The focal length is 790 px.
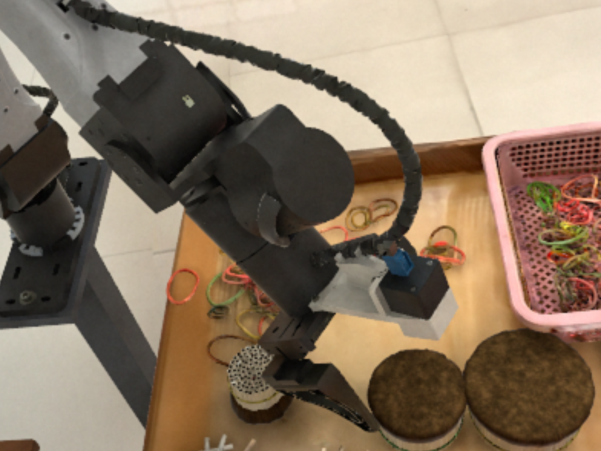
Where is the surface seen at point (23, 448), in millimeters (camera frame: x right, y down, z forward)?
(-359, 290, 1025)

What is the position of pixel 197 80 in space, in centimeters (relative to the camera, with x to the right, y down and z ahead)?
(-6.7, -9.3, 50.9)

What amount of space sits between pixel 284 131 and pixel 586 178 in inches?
15.97

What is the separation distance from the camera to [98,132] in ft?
1.64

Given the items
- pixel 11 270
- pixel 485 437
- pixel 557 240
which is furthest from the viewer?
pixel 11 270

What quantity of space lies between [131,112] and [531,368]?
0.34m

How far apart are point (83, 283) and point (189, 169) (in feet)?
0.99

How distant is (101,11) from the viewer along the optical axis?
46.8 cm

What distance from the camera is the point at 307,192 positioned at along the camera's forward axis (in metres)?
0.45

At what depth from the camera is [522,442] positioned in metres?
0.55

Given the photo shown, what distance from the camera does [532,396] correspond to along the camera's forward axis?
563 millimetres

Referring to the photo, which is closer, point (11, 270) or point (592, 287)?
point (592, 287)

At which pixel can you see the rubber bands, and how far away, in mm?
(572, 235), 682 mm

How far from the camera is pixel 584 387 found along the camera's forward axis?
0.56 meters

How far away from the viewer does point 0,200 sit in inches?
27.23

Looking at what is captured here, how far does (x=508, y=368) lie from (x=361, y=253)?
16.9cm

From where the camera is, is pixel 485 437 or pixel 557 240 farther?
pixel 557 240

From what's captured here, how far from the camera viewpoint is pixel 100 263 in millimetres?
870
